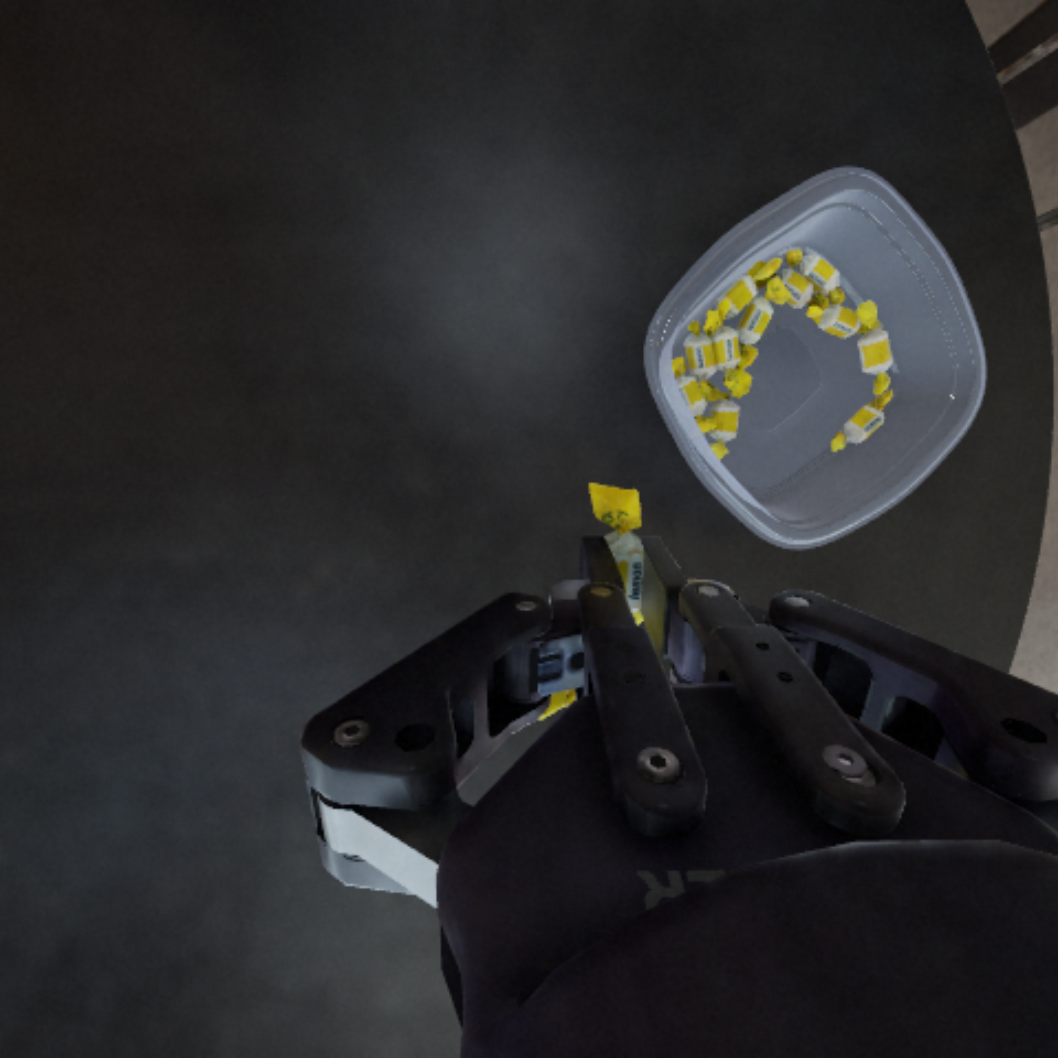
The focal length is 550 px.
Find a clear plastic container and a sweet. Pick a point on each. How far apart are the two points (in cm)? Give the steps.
Clear plastic container: pixel (827, 391), depth ≈ 34.9 cm
Sweet: pixel (735, 386), depth ≈ 32.8 cm
Gap in the image plane ≈ 6.6 cm
Depth gap = 34.9 − 32.8 = 2.1 cm
Distance = √(gap in the image plane² + depth gap²) = √(6.6² + 2.1²) = 6.9 cm
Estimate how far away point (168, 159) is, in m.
0.302
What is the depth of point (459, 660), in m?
0.099
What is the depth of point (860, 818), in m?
0.068
